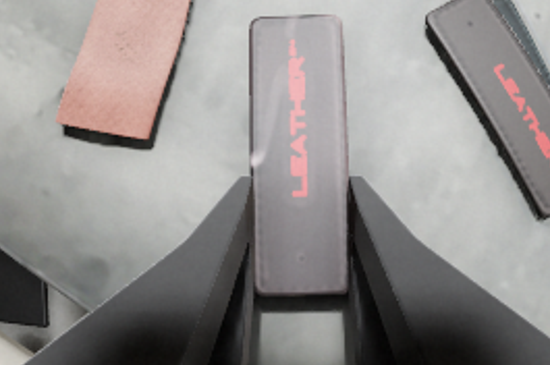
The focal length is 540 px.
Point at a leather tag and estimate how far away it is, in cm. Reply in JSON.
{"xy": [279, 152], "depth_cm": 11.9}
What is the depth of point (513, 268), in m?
0.14
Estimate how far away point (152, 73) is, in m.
0.14
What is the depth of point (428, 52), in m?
0.14
